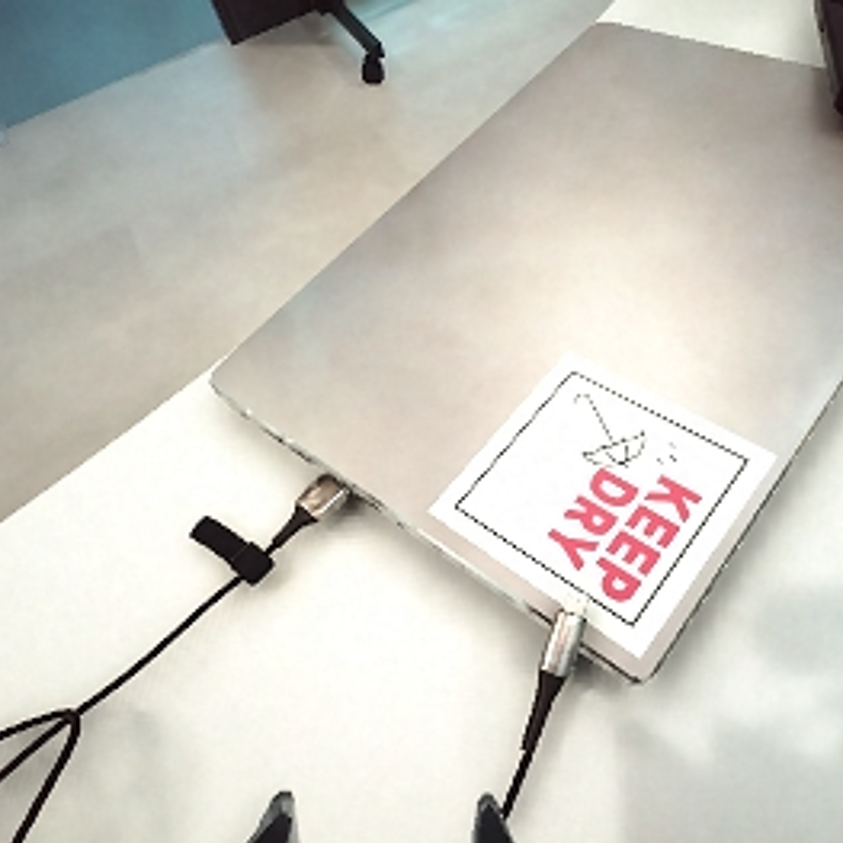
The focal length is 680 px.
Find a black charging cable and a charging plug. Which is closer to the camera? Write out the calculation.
Black charging cable: pixel (232, 549), depth ≈ 27.6 cm
Charging plug: pixel (559, 661), depth ≈ 21.1 cm
Comparison: 21.1 < 27.6
Closer: charging plug
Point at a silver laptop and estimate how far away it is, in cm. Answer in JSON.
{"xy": [594, 245], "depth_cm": 30.9}
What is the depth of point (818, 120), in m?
0.329
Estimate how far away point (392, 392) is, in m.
0.283
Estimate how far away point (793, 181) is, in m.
0.310
